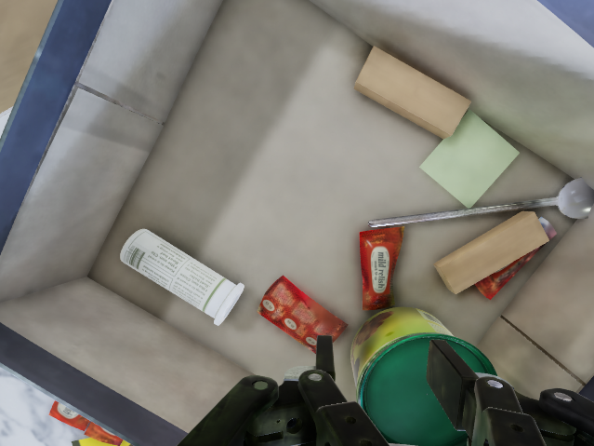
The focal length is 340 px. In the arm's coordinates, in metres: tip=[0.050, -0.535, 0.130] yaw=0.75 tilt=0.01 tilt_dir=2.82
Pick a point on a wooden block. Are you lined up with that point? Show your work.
Wooden block: pixel (443, 116)
Spot straight below the gripper: (354, 291)
Gap right in the picture ≈ 0.052 m
Gap up in the picture ≈ 0.129 m
Picture right, in the arm's axes = (cos(yaw), sin(yaw)) = (cos(0.75), sin(0.75)) = (0.732, 0.682)
Picture up, in the arm's axes = (-sin(yaw), cos(yaw)) = (-0.682, 0.732)
Move = gap right × picture right + gap up × picture up = 0.052 × (0.732, 0.682) + 0.129 × (-0.682, 0.732) = (-0.050, 0.130) m
New position = tip + move = (0.050, -0.535) + (-0.050, 0.130) = (0.000, -0.405) m
Length of the move = √((-0.050)² + 0.130²) = 0.139 m
Lined up (within 0.02 m)? 0.139 ≥ 0.02, so no
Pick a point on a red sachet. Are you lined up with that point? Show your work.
Red sachet: pixel (384, 254)
Spot straight below the gripper: (354, 291)
Gap right in the picture ≈ 0.019 m
Gap up in the picture ≈ 0.033 m
Picture right, in the arm's axes = (cos(yaw), sin(yaw)) = (cos(0.75), sin(0.75)) = (0.732, 0.682)
Picture up, in the arm's axes = (-sin(yaw), cos(yaw)) = (-0.682, 0.732)
Move = gap right × picture right + gap up × picture up = 0.019 × (0.732, 0.682) + 0.033 × (-0.682, 0.732) = (-0.009, 0.037) m
New position = tip + move = (0.050, -0.535) + (-0.009, 0.037) = (0.041, -0.498) m
Length of the move = √((-0.009)² + 0.037²) = 0.038 m
Lined up (within 0.02 m)? 0.038 ≥ 0.02, so no
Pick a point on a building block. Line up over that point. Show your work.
Building block: pixel (475, 264)
Spot straight below the gripper: (354, 291)
Gap right in the picture ≈ 0.085 m
Gap up in the picture ≈ 0.027 m
Picture right, in the arm's axes = (cos(yaw), sin(yaw)) = (cos(0.75), sin(0.75)) = (0.732, 0.682)
Picture up, in the arm's axes = (-sin(yaw), cos(yaw)) = (-0.682, 0.732)
Move = gap right × picture right + gap up × picture up = 0.085 × (0.732, 0.682) + 0.027 × (-0.682, 0.732) = (0.044, 0.078) m
New position = tip + move = (0.050, -0.535) + (0.044, 0.078) = (0.094, -0.457) m
Length of the move = √(0.044² + 0.078²) = 0.090 m
Lined up before the move (within 0.02 m)? 0.090 ≥ 0.02, so no
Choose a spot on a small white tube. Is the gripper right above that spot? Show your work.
Small white tube: pixel (138, 250)
Spot straight below the gripper: (354, 291)
Gap right in the picture ≈ -0.160 m
Gap up in the picture ≈ 0.034 m
Picture right, in the arm's axes = (cos(yaw), sin(yaw)) = (cos(0.75), sin(0.75)) = (0.732, 0.682)
Picture up, in the arm's axes = (-sin(yaw), cos(yaw)) = (-0.682, 0.732)
Move = gap right × picture right + gap up × picture up = -0.160 × (0.732, 0.682) + 0.034 × (-0.682, 0.732) = (-0.140, -0.084) m
New position = tip + move = (0.050, -0.535) + (-0.140, -0.084) = (-0.090, -0.619) m
Length of the move = √((-0.140)² + (-0.084)²) = 0.163 m
Lined up (within 0.02 m)? 0.163 ≥ 0.02, so no
